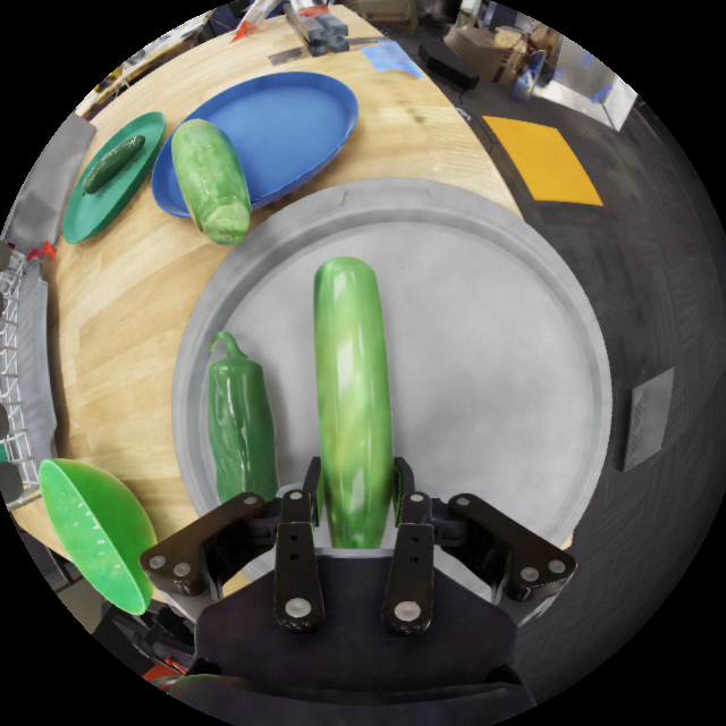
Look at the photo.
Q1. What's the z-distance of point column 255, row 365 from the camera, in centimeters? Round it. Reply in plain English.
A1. The distance between the lens and point column 255, row 365 is 13 cm.

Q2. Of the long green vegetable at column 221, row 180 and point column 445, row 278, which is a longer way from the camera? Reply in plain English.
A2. Seen from the camera, of the long green vegetable at column 221, row 180 and point column 445, row 278 the further one is point column 445, row 278.

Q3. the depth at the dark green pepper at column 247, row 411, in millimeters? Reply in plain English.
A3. In camera coordinates, the dark green pepper at column 247, row 411 has a depth of 123 mm.

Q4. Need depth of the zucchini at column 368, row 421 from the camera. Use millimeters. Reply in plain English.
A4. The zucchini at column 368, row 421 has a depth from the camera of 117 mm.

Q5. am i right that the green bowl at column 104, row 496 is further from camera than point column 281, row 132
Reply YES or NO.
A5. NO.

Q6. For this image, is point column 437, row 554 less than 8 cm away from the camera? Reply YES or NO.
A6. NO.

